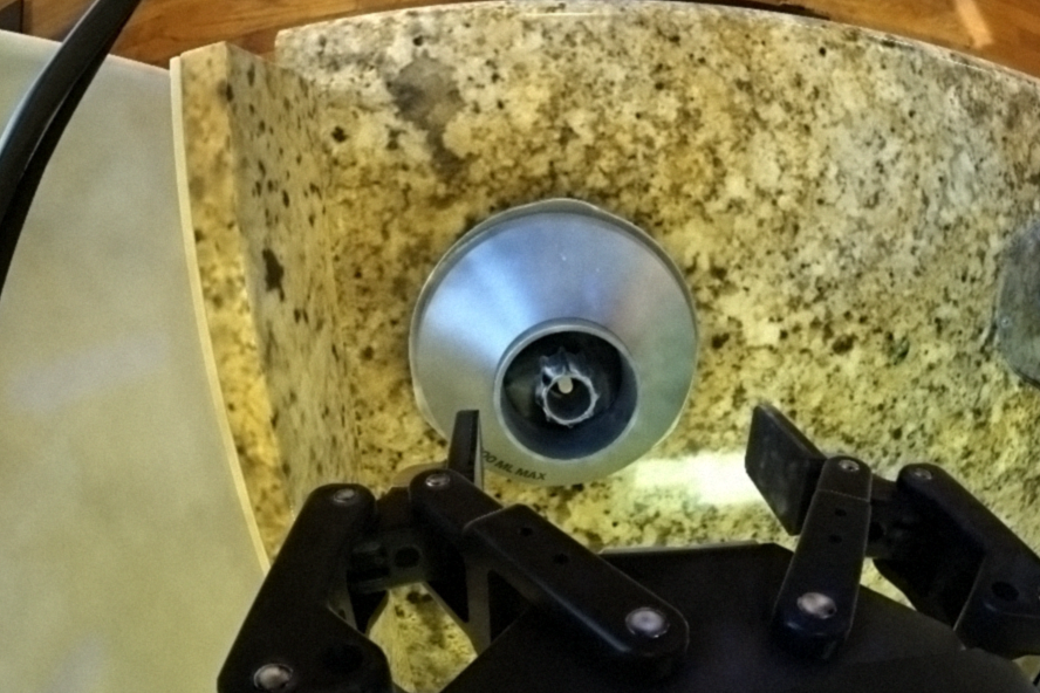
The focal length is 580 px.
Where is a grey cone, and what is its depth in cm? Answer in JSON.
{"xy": [561, 355], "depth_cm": 22.2}
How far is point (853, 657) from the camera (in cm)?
6.7
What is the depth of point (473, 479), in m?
0.123
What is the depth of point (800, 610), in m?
0.070
